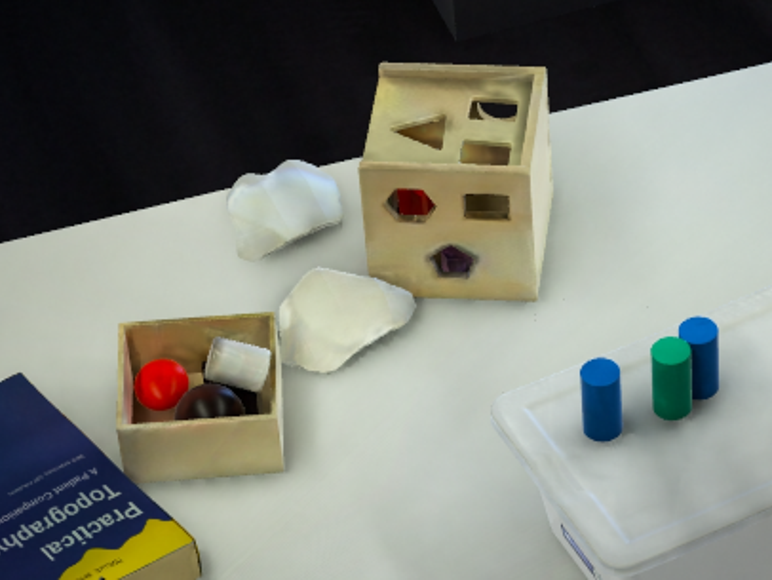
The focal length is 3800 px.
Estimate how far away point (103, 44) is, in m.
4.589
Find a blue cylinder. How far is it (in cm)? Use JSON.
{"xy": [603, 400], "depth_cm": 277.2}
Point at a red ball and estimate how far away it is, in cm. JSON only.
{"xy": [154, 375], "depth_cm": 301.2}
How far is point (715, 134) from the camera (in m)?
3.243
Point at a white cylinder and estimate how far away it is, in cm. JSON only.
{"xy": [227, 354], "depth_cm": 295.8}
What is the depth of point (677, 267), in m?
3.121
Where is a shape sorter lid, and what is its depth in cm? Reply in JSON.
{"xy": [430, 97], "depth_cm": 309.4}
